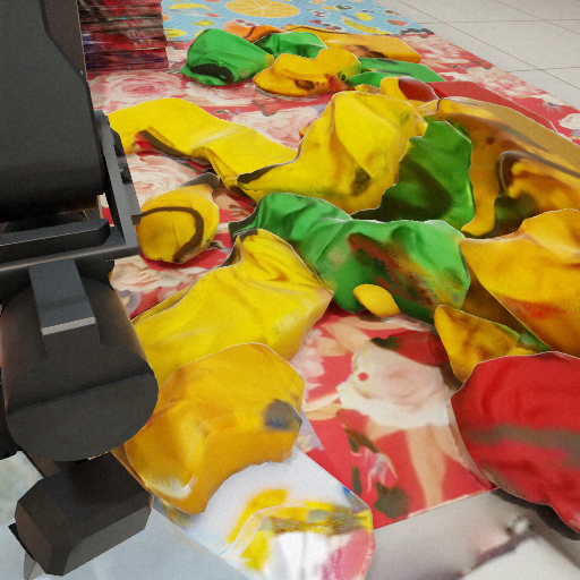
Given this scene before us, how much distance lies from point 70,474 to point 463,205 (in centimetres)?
51.3

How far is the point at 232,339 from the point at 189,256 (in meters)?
0.186

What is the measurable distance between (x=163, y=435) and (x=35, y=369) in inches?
8.05

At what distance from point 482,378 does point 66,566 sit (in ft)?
1.200

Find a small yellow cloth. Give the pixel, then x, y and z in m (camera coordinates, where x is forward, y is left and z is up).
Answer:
[172, 223], at (0.654, 0.137, 0.077)

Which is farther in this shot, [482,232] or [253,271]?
[482,232]

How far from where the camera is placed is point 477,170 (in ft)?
2.140

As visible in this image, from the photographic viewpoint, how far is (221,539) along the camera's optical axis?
40.0 centimetres

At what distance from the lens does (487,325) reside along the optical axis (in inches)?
21.45

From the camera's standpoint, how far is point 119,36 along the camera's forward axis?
1.066 metres

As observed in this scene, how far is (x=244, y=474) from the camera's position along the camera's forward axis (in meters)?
0.442

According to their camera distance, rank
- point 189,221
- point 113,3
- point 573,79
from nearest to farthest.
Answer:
point 189,221 < point 113,3 < point 573,79

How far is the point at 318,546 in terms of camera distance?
1.325 ft

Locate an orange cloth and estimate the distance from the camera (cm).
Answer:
(214, 436), 40.6 cm

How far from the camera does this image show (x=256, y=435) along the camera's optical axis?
1.370ft

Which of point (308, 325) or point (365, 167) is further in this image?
point (365, 167)

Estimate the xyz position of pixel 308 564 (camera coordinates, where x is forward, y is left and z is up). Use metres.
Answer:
(0.393, -0.013, -0.192)

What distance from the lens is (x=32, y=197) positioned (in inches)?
9.60

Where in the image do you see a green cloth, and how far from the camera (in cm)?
(221, 48), 108.5 cm

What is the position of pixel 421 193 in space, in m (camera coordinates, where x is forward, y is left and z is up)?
(0.648, -0.152, 0.112)
